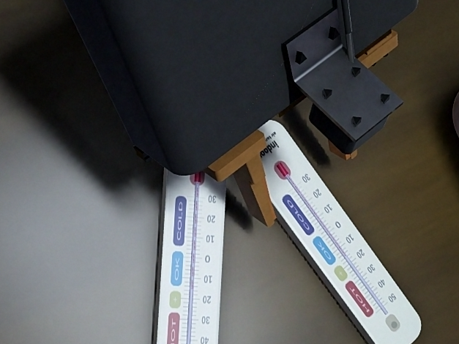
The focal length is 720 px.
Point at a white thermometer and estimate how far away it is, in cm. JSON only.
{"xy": [343, 273], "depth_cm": 38.1}
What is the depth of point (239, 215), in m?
0.373
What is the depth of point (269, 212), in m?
0.346
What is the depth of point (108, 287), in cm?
34.7
